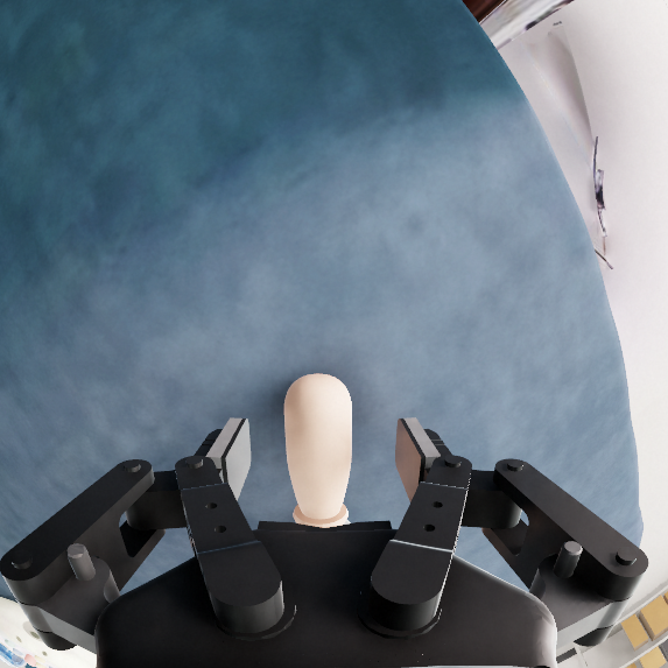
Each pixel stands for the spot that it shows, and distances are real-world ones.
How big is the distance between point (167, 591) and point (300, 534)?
0.032 meters

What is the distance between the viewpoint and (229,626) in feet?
0.153

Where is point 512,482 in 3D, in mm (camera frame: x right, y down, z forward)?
(49, 41, 92)

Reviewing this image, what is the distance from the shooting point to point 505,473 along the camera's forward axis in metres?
0.096

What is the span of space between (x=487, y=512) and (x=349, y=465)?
0.219ft

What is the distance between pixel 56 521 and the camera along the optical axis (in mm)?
65

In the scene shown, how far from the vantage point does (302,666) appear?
0.041 metres

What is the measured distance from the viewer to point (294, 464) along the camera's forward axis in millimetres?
147

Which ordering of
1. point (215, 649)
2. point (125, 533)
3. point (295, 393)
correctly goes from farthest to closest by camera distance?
point (295, 393) → point (125, 533) → point (215, 649)

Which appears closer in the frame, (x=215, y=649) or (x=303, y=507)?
(x=215, y=649)

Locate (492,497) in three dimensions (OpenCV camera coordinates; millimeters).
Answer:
(46, 48, 97)

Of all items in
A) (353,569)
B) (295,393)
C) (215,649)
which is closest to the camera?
(215,649)

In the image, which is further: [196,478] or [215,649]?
[196,478]

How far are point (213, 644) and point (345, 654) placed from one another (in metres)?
0.021

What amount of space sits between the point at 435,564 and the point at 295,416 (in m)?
0.095

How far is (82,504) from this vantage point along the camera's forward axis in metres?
0.074

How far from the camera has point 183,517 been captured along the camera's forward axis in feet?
0.320

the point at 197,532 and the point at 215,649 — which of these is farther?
the point at 197,532

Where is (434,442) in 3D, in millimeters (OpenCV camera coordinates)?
(37, 40, 131)

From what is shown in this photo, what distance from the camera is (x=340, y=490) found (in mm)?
150

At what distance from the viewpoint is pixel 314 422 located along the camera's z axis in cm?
14.1

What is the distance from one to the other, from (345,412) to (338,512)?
5.0cm

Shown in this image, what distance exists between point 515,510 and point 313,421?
80 mm
